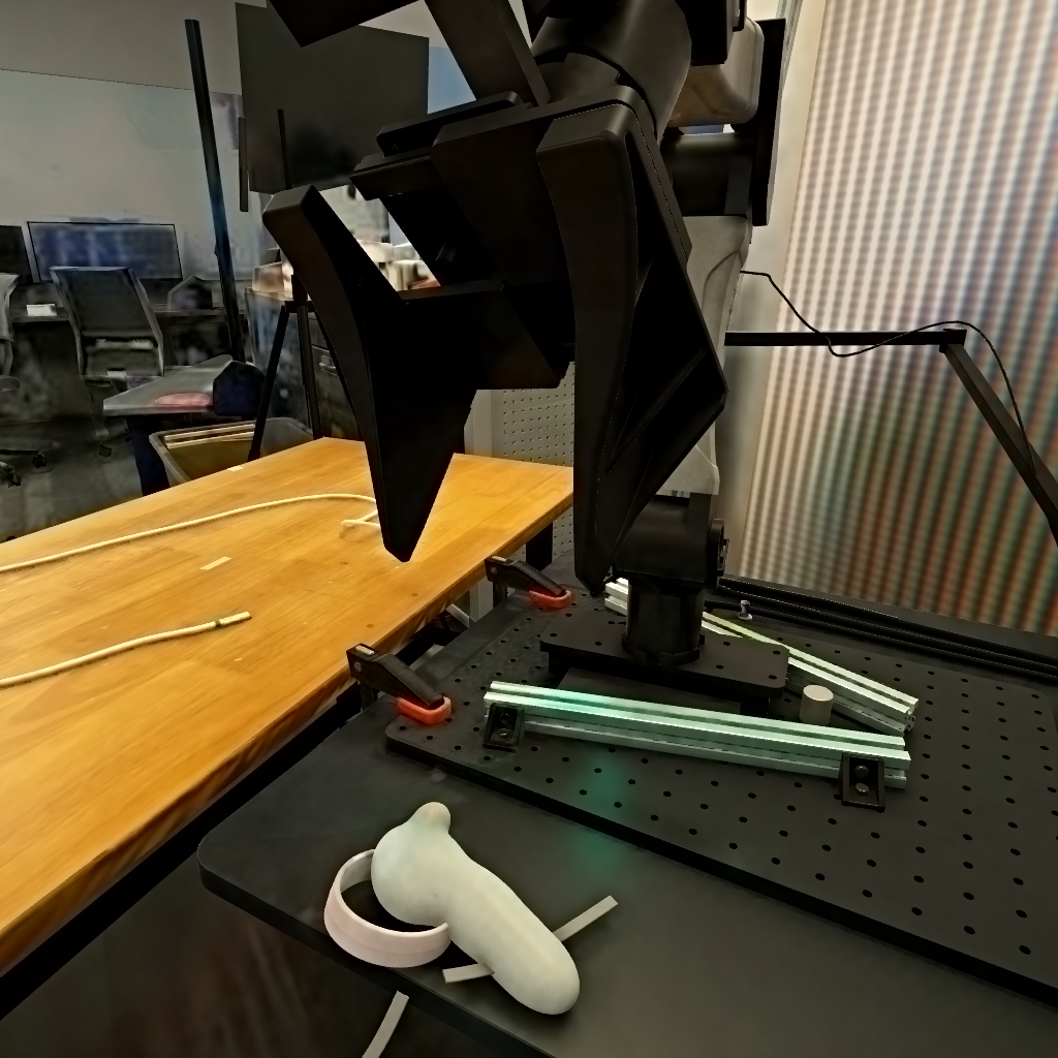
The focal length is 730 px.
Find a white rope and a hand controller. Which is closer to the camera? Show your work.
White rope: at (99, 546), depth ≈ 93.3 cm
Hand controller: at (503, 926), depth ≈ 36.8 cm
Compare the depths: 36.8 < 93.3
Closer: hand controller
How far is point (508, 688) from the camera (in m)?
0.571
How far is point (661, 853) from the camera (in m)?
0.461
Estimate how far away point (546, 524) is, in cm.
107.4
